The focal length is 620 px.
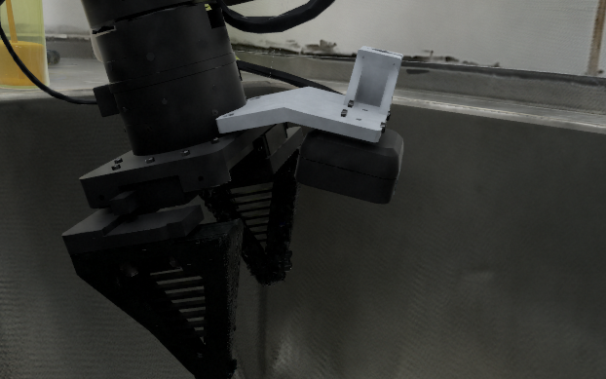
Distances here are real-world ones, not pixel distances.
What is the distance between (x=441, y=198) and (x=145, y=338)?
0.287 m

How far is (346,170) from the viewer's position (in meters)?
0.247

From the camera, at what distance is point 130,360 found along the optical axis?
0.544 m

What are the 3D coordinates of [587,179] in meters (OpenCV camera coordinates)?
(0.192, -0.007, 0.411)

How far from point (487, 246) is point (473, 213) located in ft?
0.089

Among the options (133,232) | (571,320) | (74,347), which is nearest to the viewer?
(133,232)

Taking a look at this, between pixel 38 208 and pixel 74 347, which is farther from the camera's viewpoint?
pixel 74 347

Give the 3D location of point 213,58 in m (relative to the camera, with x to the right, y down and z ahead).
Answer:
(-0.038, -0.056, 0.264)

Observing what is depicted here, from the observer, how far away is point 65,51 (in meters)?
0.754

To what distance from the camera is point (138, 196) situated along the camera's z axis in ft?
0.825

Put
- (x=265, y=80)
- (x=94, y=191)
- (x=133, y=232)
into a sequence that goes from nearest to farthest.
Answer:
(x=133, y=232) < (x=94, y=191) < (x=265, y=80)

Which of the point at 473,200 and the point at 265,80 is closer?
the point at 473,200

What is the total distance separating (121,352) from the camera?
536 mm

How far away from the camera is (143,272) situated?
0.249m

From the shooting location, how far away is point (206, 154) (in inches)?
9.33

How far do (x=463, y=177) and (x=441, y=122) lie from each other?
4.6 centimetres

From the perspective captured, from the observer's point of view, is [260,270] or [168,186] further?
[260,270]

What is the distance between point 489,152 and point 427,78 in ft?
0.360

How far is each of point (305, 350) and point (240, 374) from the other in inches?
3.14

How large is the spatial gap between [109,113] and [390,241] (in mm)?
308

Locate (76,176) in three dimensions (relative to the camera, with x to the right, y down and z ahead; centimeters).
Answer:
(-17.3, -1.0, 47.4)

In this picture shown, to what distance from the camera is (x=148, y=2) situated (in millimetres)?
249

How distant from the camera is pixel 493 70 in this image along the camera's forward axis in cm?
49.3
